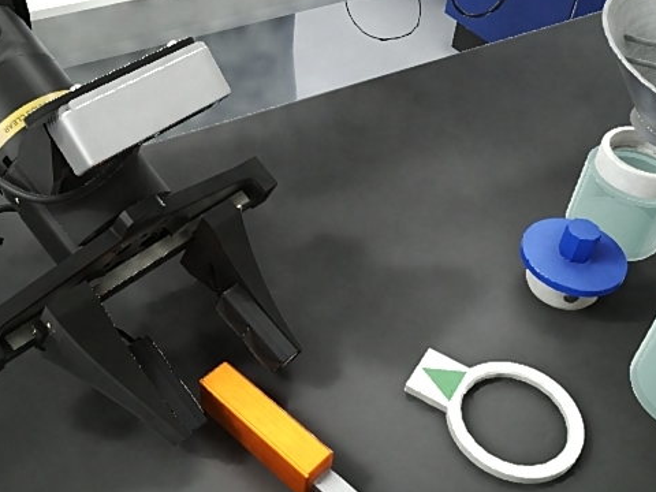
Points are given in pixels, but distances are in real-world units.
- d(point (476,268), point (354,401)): 115mm
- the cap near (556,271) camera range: 401mm
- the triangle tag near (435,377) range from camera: 371mm
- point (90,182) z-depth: 321mm
